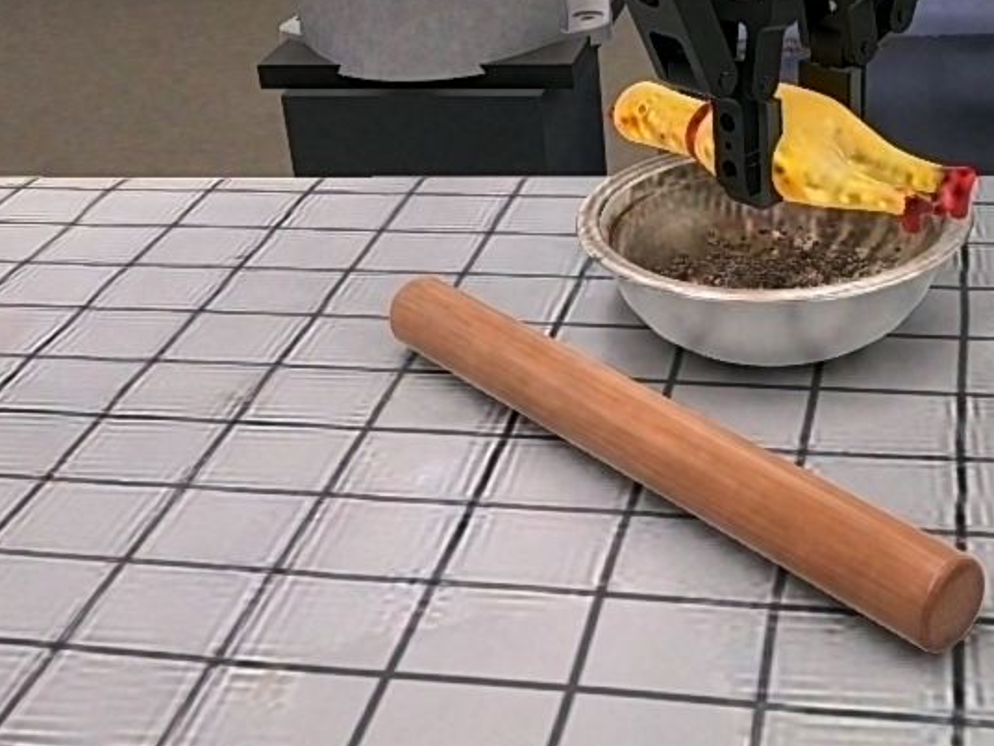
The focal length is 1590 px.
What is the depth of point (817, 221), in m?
0.597
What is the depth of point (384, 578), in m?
0.446
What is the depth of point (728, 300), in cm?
49.3
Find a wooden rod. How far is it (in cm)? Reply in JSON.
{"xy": [839, 548], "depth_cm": 40.8}
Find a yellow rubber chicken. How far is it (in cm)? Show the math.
Location: (839, 171)
Endpoints: (779, 140), (969, 191)
Span in the image = √((969 - 779)² + (191 - 140)²) = 197 px
Physical span ≈ 6.2 cm
Depth = focal length × physical span / span in the image = 1590 × 6.2 / 197 = 50.0 cm
